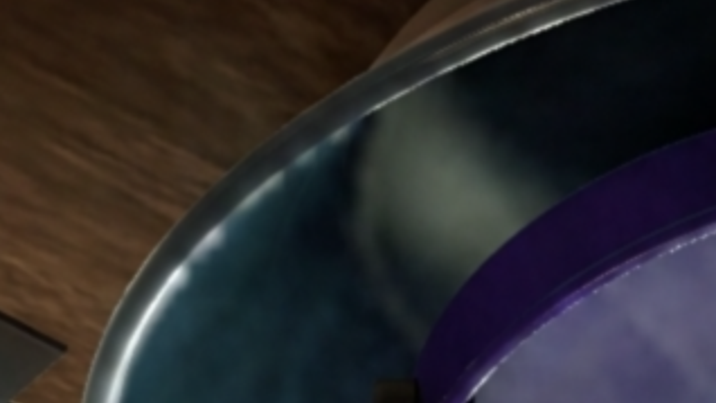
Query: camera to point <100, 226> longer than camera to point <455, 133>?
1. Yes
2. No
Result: 1
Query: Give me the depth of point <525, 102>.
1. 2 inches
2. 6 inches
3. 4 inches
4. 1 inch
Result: 2
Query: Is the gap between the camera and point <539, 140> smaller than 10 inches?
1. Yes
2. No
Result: 1
